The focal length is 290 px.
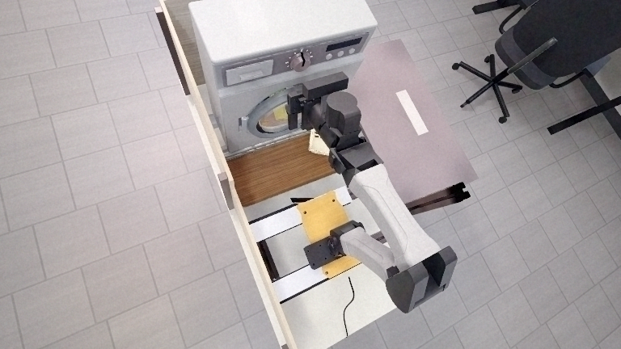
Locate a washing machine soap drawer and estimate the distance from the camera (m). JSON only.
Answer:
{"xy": [242, 74], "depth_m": 0.602}

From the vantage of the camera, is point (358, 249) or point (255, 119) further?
point (255, 119)

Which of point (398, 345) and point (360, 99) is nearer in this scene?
point (360, 99)

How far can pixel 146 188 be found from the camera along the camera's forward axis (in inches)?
67.58

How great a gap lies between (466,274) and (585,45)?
4.970 feet

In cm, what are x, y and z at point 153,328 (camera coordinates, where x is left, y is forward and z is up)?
(82.5, 153.0, -80.8)

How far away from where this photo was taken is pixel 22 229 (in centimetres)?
153.2

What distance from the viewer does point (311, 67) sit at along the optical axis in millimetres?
697

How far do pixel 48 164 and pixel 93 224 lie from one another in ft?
1.44

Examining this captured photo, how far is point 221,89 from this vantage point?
63.1 cm

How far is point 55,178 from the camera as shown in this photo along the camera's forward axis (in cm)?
163.3

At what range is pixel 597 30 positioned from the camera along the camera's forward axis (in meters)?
1.53

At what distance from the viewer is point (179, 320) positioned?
1.56 m

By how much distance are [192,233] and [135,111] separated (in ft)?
2.81

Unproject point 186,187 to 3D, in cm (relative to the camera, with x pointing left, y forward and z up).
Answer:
(75.1, 176.6, -7.6)

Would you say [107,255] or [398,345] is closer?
[107,255]

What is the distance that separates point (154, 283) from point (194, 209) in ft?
1.45

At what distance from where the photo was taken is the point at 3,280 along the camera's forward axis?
1456 millimetres
